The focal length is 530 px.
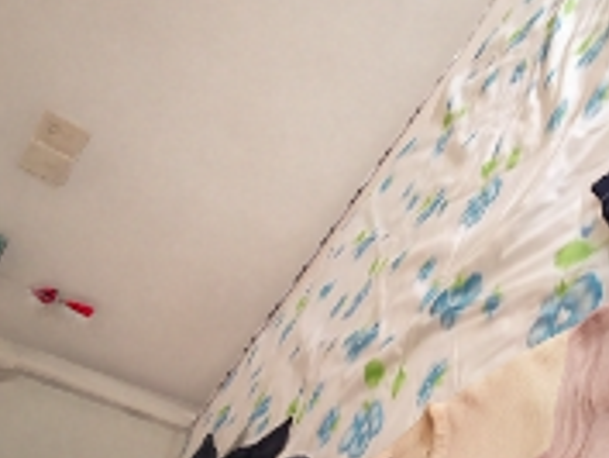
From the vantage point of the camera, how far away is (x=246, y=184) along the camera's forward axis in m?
1.673

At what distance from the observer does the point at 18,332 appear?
185.3cm

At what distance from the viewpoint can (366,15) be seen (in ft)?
4.947

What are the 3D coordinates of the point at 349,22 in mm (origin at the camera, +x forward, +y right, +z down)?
(1518, 164, -541)

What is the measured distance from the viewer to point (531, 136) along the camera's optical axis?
28.89 inches

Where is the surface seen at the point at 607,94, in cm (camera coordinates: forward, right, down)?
(56.6, 36.2, -16.7)

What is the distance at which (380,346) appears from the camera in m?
0.779

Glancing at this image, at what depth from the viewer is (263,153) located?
5.389 ft

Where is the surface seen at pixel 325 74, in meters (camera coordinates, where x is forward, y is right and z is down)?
(1.563, 0.104, -0.413)

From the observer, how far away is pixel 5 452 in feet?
4.956

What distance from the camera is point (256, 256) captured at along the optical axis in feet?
5.702

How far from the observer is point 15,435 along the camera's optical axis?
5.137 ft
